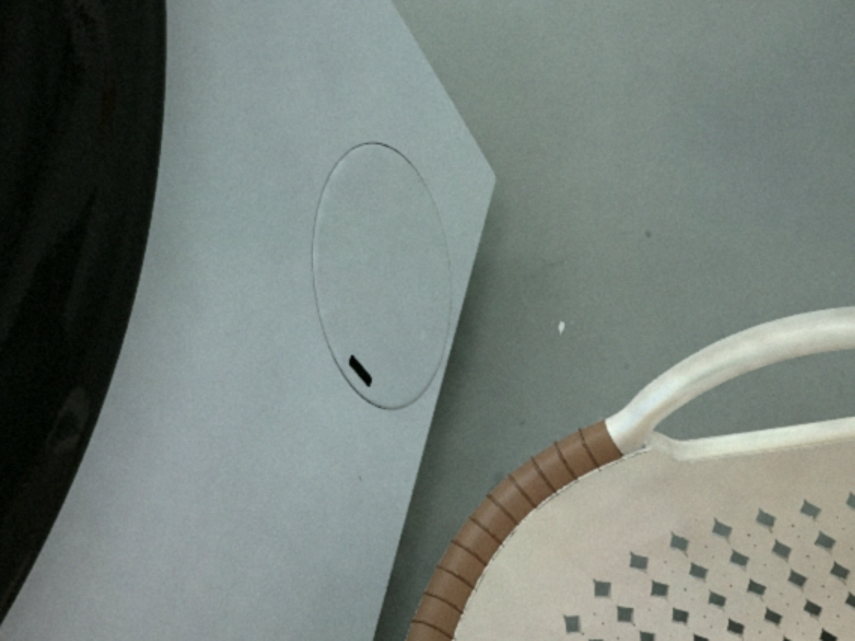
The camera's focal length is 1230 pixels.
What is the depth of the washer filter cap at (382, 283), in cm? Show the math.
Actual span ~ 10.8 cm
Edge pixels: (372, 144), (391, 407)
Span in pixels = sqrt((391 - 372)**2 + (407 - 144)**2) = 264 px
Distance from the camera = focal length * actual span / span in pixels = 1230 * 10.8 / 264 = 50.3 cm
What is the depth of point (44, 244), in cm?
29.3
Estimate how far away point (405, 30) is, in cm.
54.2
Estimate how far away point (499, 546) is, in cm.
32.7
